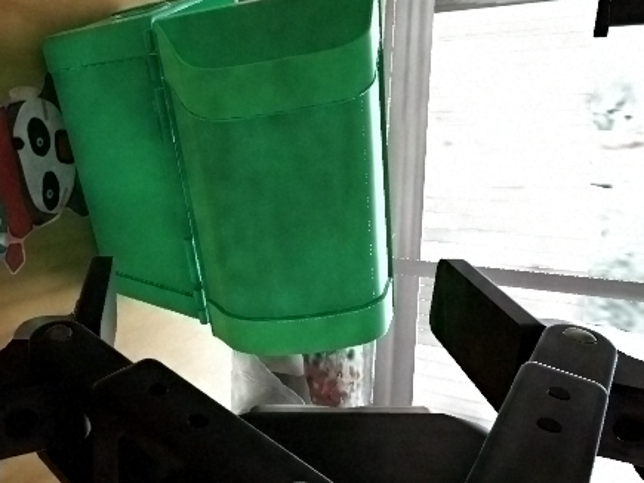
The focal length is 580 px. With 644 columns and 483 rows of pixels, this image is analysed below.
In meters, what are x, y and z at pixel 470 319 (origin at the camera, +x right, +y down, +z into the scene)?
(0.032, 0.017, 0.155)

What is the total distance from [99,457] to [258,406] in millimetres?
27

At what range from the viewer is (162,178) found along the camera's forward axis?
23.2 centimetres

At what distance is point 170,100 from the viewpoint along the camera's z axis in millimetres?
201

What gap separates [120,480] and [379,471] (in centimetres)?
3.9

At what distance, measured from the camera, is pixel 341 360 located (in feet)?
4.743

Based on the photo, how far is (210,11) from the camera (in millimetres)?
189

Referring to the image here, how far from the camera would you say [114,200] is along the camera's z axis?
248 millimetres

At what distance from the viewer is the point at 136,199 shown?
0.798 ft

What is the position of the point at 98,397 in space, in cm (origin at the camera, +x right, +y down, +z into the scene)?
(-3.5, 2.4, 8.7)

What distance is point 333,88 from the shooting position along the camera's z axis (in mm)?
179

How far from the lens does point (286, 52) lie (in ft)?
0.567

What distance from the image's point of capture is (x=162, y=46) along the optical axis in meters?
0.187

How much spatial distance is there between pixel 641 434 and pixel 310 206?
102mm

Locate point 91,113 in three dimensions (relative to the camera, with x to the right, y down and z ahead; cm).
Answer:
(-9.8, -5.5, 22.7)
